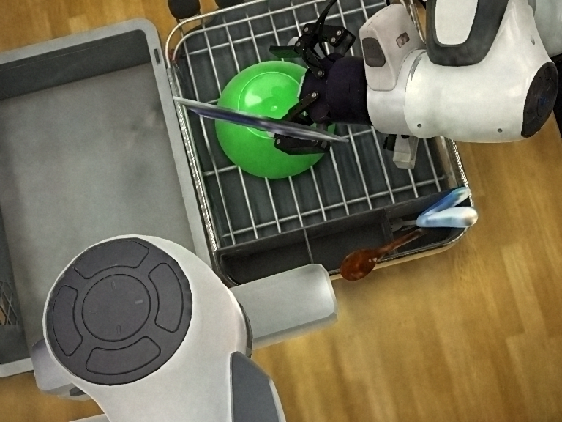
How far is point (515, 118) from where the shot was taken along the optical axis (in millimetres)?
804

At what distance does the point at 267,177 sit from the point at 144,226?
18.4 centimetres

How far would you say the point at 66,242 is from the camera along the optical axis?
117.0 centimetres

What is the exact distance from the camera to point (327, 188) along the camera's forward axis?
1.129 meters

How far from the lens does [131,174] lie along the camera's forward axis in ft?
3.873

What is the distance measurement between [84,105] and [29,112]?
0.077 m

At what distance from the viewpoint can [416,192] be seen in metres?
1.109

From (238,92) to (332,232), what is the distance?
0.686 feet

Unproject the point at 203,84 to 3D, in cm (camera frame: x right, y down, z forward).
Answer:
(-10.5, -17.1, 117.2)

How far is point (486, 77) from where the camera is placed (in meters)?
0.812

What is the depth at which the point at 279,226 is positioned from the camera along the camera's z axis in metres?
1.110

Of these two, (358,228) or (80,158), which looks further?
(80,158)

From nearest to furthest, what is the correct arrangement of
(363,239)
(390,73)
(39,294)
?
(390,73) < (363,239) < (39,294)

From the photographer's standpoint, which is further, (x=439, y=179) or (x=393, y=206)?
(x=439, y=179)

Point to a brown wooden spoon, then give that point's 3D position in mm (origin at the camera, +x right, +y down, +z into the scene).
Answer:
(366, 260), at (95, 55, 968)

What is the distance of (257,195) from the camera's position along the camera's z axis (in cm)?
113.3

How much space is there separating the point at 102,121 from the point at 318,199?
0.323m

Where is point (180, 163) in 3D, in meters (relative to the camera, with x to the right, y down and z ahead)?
(-0.123, -0.058, 1.060)
